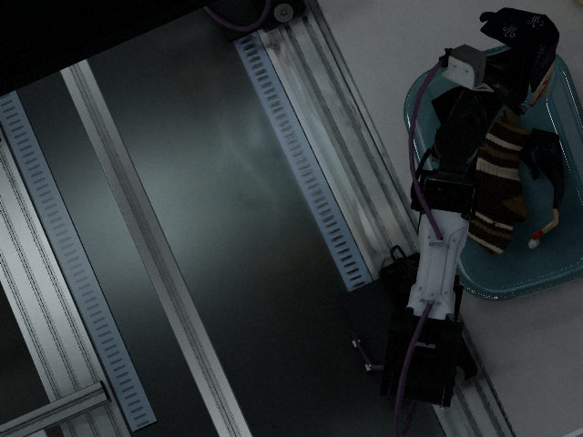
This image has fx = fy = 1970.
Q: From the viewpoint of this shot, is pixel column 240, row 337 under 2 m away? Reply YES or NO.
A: NO
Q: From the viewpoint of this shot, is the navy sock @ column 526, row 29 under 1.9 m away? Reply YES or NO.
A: NO
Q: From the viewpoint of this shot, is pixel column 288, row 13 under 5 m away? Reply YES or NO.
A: YES
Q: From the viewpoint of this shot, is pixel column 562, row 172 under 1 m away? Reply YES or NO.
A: NO
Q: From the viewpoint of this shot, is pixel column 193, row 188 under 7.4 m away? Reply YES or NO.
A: YES
